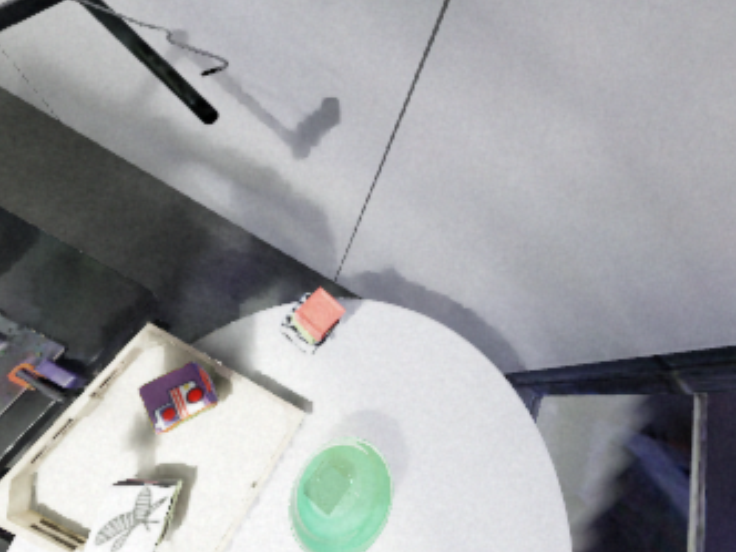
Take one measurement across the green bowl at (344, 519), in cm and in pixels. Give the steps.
Physical size ≈ 15.4 cm
Opposite edges: (288, 499), (392, 499)
Size in pixels = 392 - 288 = 104 px
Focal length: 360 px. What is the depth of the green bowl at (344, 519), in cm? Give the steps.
Distance = focal length · physical size / size in pixels = 360 · 15.4 / 104 = 53.3 cm
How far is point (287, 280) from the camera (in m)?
1.779
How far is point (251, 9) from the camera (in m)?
0.720
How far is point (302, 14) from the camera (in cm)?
67.7
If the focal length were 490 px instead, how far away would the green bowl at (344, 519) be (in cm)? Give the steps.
Distance = focal length · physical size / size in pixels = 490 · 15.4 / 104 = 72.6 cm
